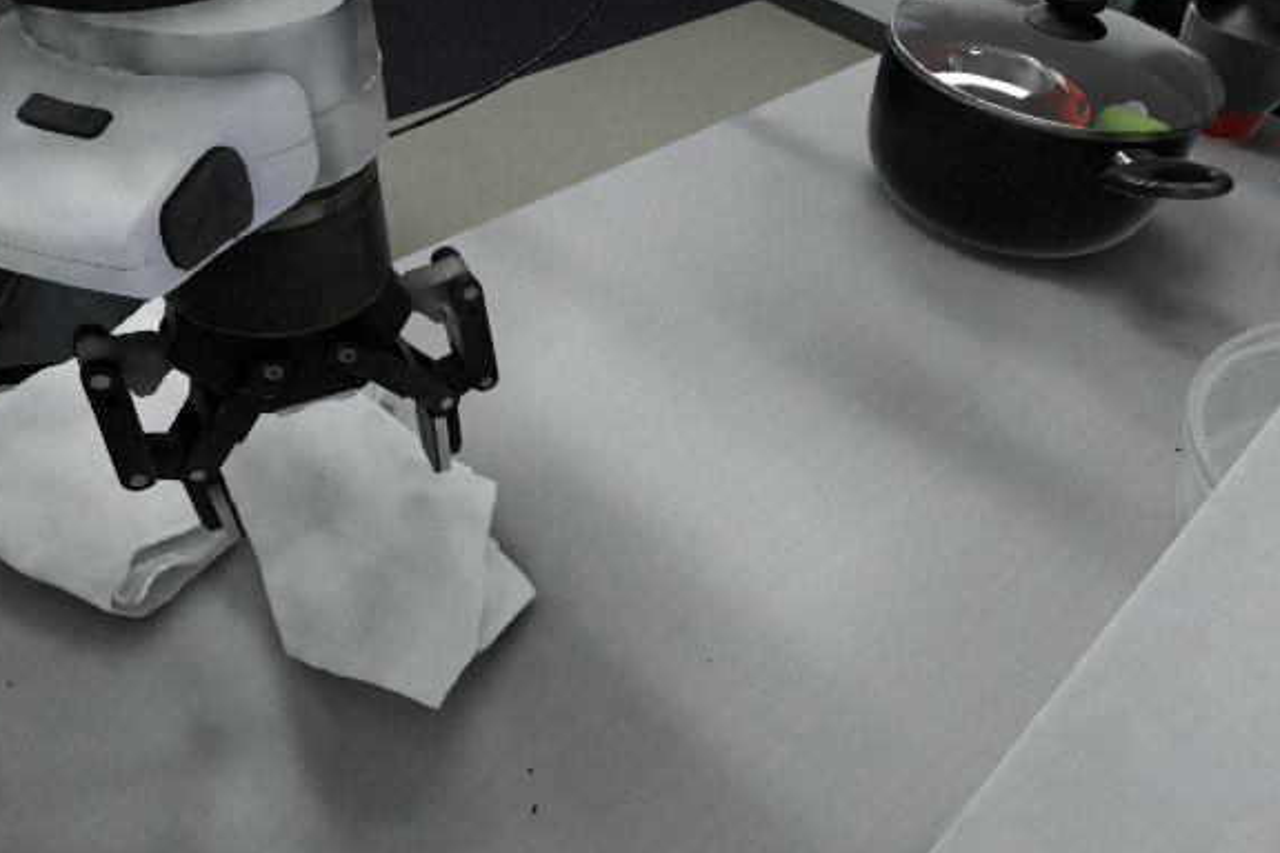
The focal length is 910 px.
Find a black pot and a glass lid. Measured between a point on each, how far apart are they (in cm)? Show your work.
Black pot: pixel (996, 165), depth ≈ 62.5 cm
Glass lid: pixel (1116, 96), depth ≈ 61.1 cm
Gap across the image ≈ 8.6 cm
Depth gap = 62.5 − 61.1 = 1.4 cm
Total distance = √(gap across the image² + depth gap²) = √(8.6² + 1.4²) = 8.7 cm
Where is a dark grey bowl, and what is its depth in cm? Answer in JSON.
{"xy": [1245, 47], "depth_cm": 78.3}
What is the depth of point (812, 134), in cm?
78.8
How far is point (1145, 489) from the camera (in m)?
0.54
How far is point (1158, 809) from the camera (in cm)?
23.5
